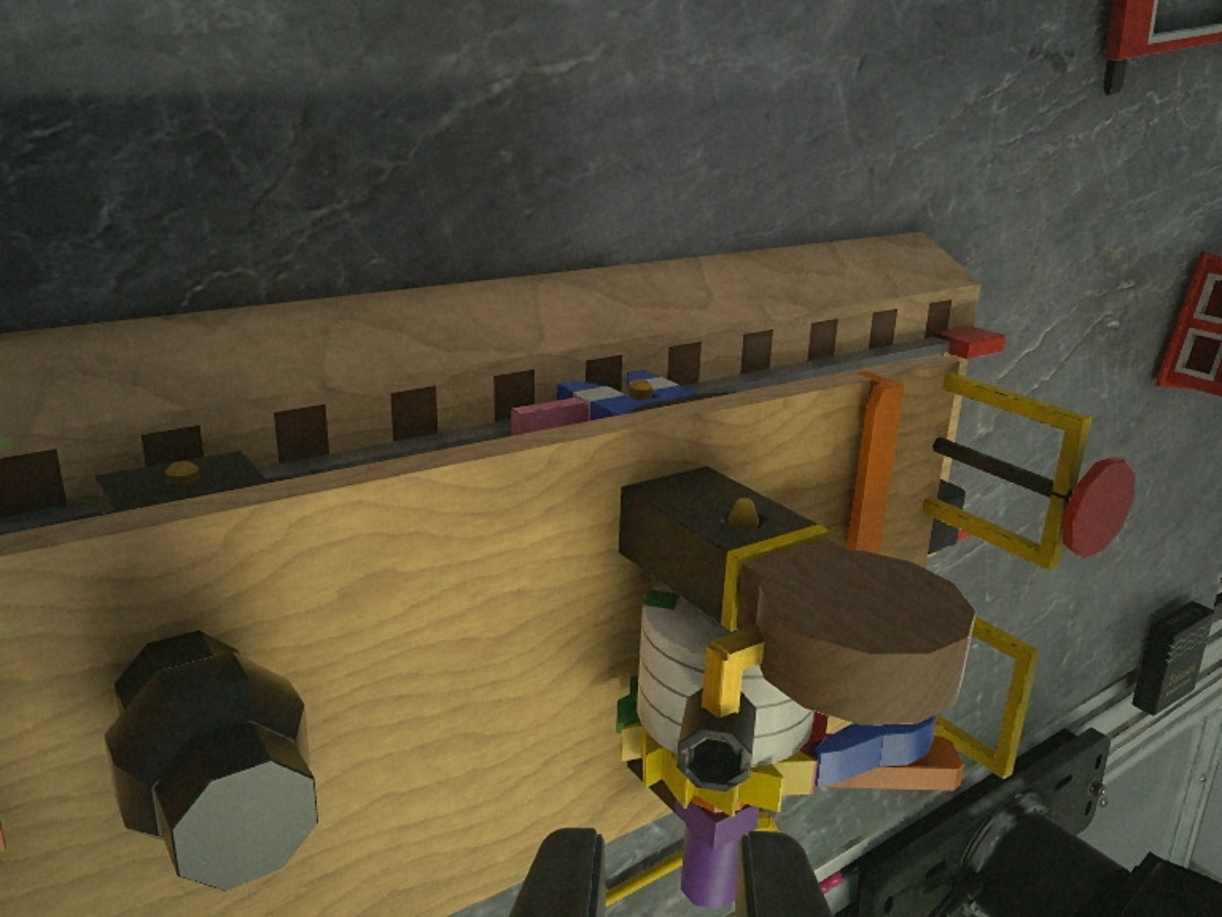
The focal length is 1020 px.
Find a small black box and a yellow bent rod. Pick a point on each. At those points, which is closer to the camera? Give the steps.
Small black box: at (1190, 629), depth ≈ 61.0 cm
Yellow bent rod: at (645, 876), depth ≈ 40.2 cm
Depths: 40.2 < 61.0
Closer to the camera: yellow bent rod
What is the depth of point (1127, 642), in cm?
60.6
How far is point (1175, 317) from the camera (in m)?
0.508
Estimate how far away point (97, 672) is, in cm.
16.6
